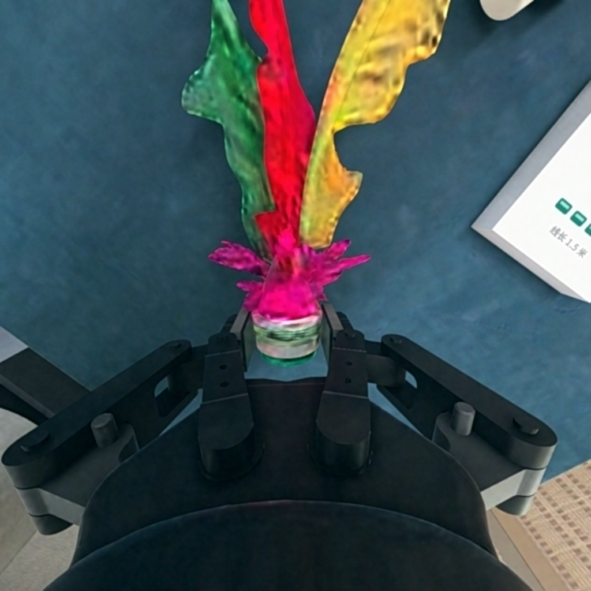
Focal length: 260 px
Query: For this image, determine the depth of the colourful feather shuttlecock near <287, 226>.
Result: 133 mm.
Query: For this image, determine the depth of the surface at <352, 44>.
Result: 101 mm.
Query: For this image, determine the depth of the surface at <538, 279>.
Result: 221 mm.
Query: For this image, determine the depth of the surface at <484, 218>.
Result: 194 mm.
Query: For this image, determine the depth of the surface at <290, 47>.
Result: 109 mm.
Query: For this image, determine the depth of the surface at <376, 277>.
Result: 218 mm.
